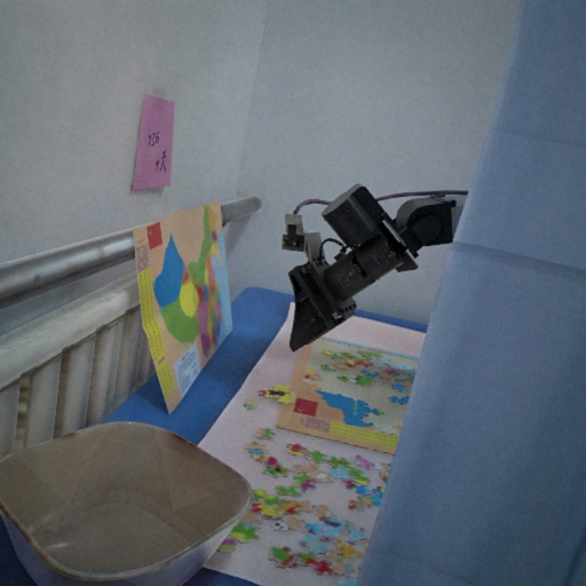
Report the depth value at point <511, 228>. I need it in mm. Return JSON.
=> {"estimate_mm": 347}
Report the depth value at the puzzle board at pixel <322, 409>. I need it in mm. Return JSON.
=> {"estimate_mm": 992}
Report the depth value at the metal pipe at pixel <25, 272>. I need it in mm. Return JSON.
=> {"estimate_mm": 602}
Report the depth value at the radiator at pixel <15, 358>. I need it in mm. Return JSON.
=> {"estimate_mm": 619}
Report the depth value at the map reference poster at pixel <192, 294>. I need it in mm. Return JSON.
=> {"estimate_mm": 1045}
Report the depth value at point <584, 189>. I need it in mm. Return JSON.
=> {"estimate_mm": 332}
